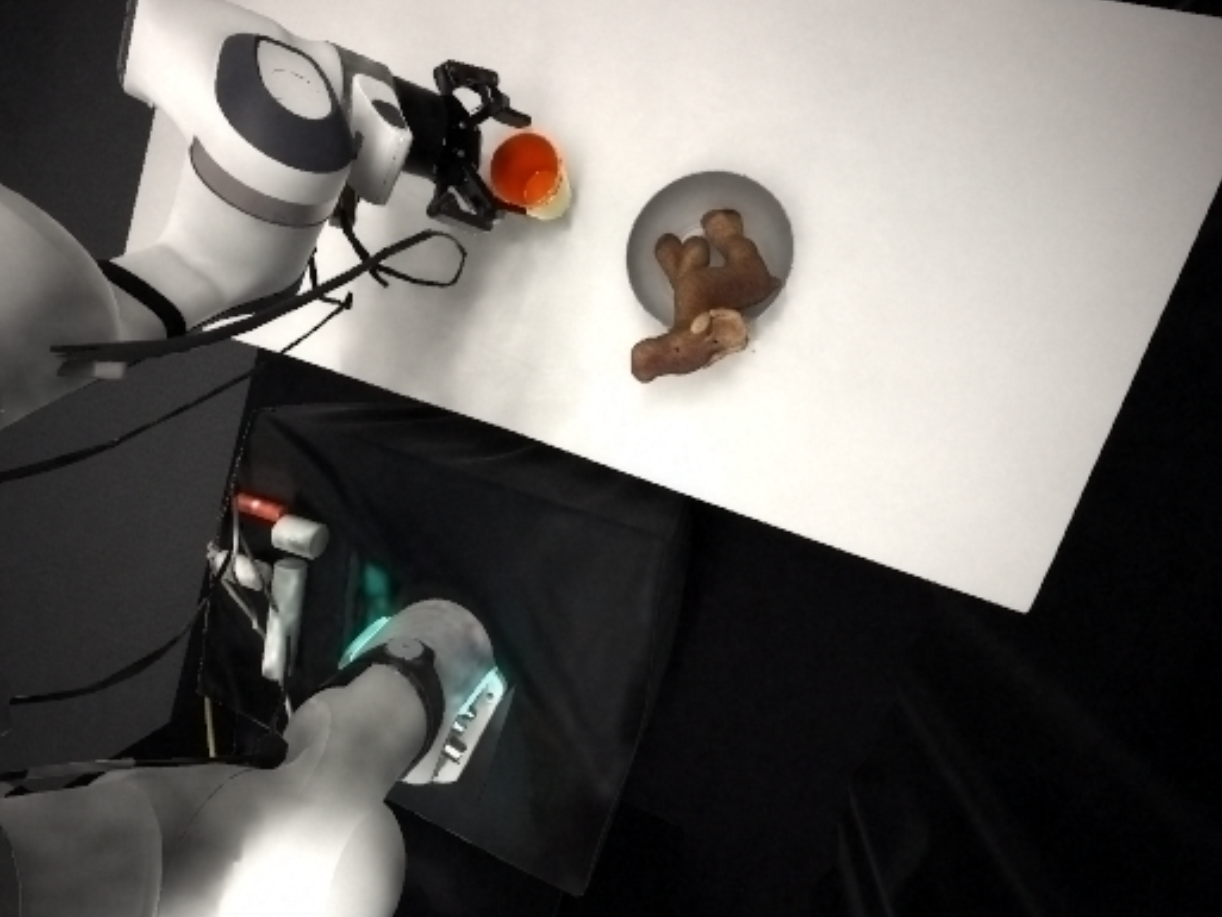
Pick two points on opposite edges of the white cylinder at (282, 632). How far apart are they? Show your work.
Actual size ~ 15.3 cm
Endpoints: (277, 678), (292, 557)
Apparent size = sqrt((292 - 277)**2 + (678 - 557)**2) = 122 px
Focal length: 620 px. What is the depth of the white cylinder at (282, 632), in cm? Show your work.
Depth = focal length * actual size / apparent size = 620 * 15.3 / 122 = 77.8 cm
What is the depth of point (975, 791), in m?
0.978
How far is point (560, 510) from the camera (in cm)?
72.2
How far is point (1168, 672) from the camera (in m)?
0.727
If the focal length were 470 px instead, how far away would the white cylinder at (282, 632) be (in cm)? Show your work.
Depth = focal length * actual size / apparent size = 470 * 15.3 / 122 = 58.9 cm
